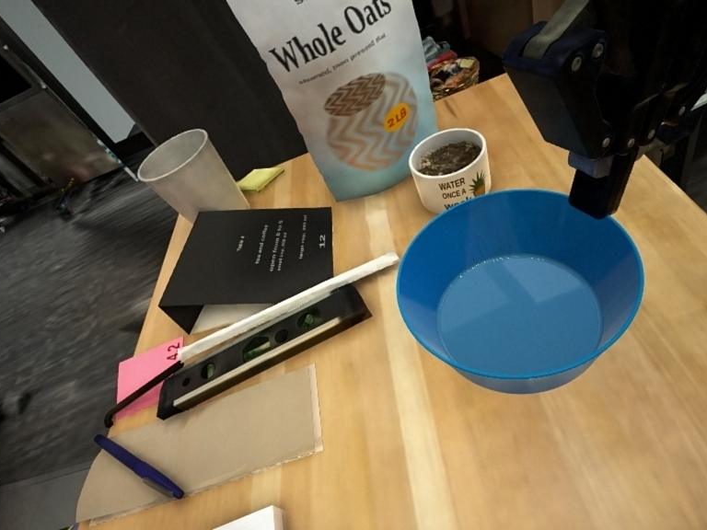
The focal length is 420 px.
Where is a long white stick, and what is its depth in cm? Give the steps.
Position in the image: (217, 339)
Edge pixels: (177, 357), (396, 255)
Size in the image = sqrt((396 - 177)^2 + (357 - 255)^2) = 242 px
True size ≈ 24.2 cm
Depth = focal length * true size / size in the image = 420 * 24.2 / 242 = 42.0 cm
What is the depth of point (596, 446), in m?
0.272
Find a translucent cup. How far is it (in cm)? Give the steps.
Position in the image: (185, 182)
Edge pixels: (164, 200), (225, 164)
Size in the image = sqrt((225 - 164)^2 + (200 - 164)^2) = 71 px
True size ≈ 8.8 cm
Depth = focal length * true size / size in the image = 420 * 8.8 / 71 = 52.1 cm
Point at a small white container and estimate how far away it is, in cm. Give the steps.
Position in the image: (458, 190)
Edge pixels: (415, 181), (487, 155)
Size in the image = sqrt((487 - 415)^2 + (181 - 155)^2) = 77 px
True size ≈ 7.6 cm
Depth = focal length * true size / size in the image = 420 * 7.6 / 77 = 41.5 cm
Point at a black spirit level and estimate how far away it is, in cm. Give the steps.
Position in the image: (251, 351)
Edge pixels: (158, 400), (362, 298)
Size in the image = sqrt((362 - 158)^2 + (400 - 298)^2) = 228 px
True size ≈ 22.7 cm
Depth = focal length * true size / size in the image = 420 * 22.7 / 228 = 41.8 cm
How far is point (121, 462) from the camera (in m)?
0.387
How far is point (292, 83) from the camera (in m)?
0.407
